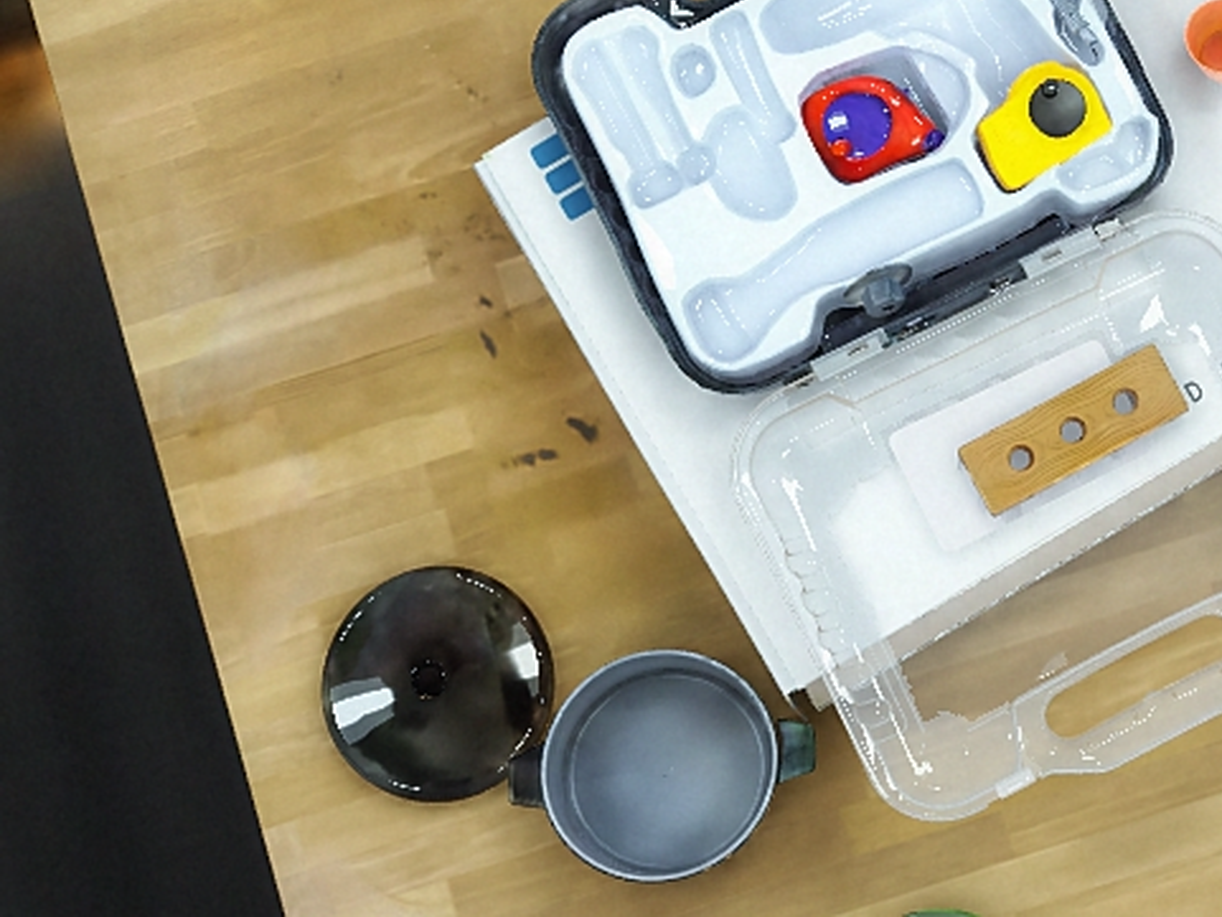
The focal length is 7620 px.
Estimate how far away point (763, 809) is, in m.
3.937
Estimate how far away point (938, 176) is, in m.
3.915
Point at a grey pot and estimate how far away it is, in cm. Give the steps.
Position in the image: (621, 755)
Opposite edges: (577, 855), (741, 678)
Span in pixels = √((741 - 577)² + (855 - 678)²) = 241 px
Physical span ≈ 12.6 cm
Depth = focal length × physical span / span in pixels = 7620 × 12.6 / 241 = 398.4 cm
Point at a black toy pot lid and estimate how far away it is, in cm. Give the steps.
Position in the image: (453, 709)
Opposite edges: (320, 684), (556, 684)
Span in pixels = 556 - 320 = 236 px
Physical span ≈ 12.4 cm
Depth = focal length × physical span / span in pixels = 7620 × 12.4 / 236 = 400.4 cm
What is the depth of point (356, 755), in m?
3.997
